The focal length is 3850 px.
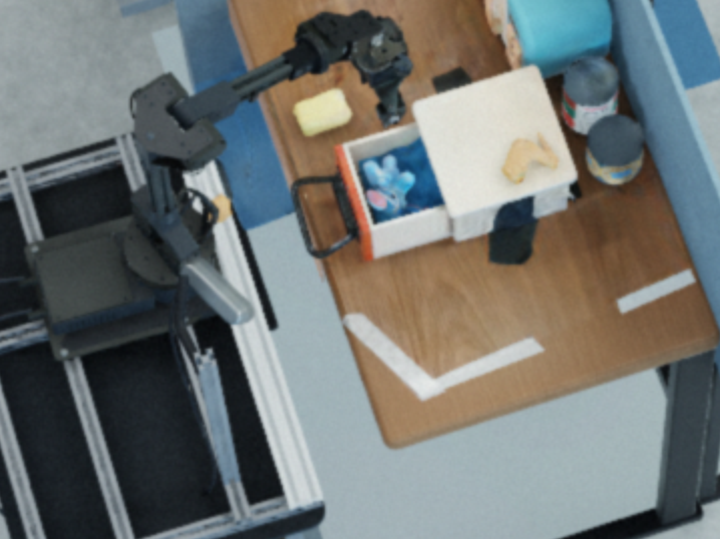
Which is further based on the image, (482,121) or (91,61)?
(91,61)

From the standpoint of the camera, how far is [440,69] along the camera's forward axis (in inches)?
175.34

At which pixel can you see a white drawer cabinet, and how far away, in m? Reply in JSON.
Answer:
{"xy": [472, 175], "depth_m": 4.291}

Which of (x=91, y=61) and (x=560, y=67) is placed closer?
(x=560, y=67)

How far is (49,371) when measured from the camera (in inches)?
171.61

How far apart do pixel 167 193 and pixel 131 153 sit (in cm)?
29.3

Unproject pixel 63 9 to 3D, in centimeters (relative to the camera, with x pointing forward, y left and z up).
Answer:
(523.8, 40.4, 35.5)

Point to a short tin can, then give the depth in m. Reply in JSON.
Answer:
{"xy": [608, 149], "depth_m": 4.351}

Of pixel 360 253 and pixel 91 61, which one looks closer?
pixel 360 253

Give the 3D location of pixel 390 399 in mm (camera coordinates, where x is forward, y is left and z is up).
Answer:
(4302, -34, -146)

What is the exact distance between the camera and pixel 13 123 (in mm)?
5176

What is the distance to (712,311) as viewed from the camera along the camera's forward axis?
4.334 m

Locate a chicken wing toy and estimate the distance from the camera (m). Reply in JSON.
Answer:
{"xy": [522, 151], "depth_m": 4.276}

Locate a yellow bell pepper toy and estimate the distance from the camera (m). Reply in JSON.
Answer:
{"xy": [321, 113], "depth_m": 4.397}

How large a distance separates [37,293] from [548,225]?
584 millimetres

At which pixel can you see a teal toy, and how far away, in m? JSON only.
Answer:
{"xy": [566, 23], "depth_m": 4.317}

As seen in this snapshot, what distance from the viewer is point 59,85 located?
519.5cm

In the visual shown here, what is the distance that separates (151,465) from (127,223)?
0.280m

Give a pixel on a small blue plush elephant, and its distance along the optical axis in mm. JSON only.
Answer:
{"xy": [388, 193], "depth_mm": 4316}

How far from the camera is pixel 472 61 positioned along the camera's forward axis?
14.619ft

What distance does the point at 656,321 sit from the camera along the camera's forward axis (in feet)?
14.190

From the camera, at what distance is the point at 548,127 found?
4310 millimetres

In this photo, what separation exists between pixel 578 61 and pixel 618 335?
0.316 m
